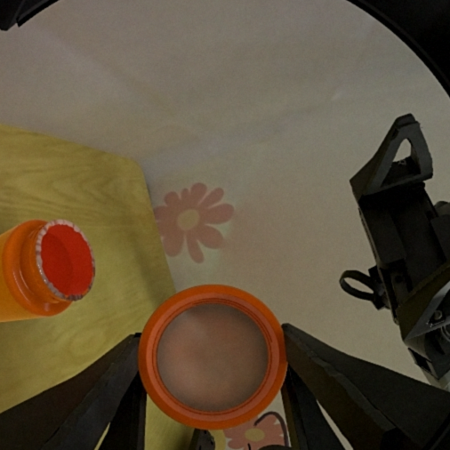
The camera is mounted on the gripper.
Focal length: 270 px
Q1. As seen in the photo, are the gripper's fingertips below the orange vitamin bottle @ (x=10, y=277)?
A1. Yes

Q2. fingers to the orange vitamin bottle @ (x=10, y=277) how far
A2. Approx. 93 millimetres

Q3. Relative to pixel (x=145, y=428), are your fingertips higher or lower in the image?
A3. Higher

